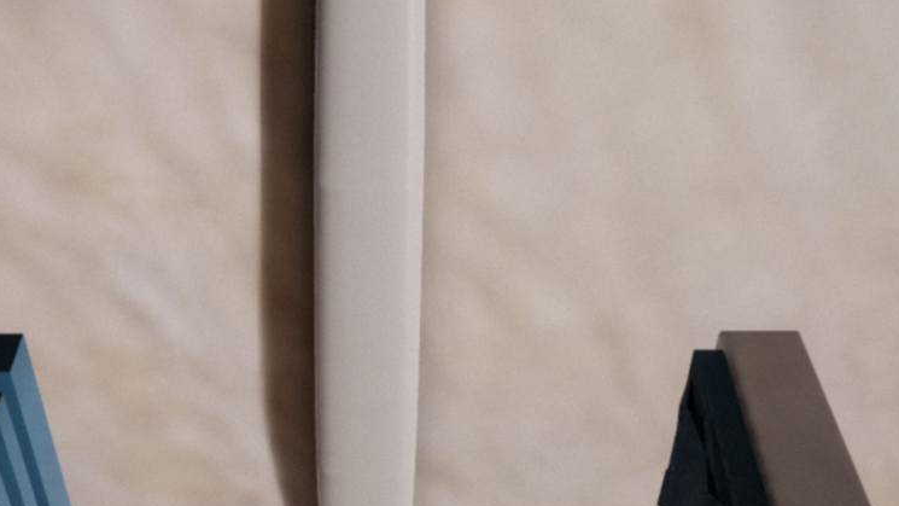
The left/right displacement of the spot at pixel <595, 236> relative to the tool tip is 2.8 cm to the right.
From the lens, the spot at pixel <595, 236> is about 14.9 cm away.
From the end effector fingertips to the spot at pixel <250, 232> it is 5.8 cm.
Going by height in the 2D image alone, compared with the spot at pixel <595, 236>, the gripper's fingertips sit lower.
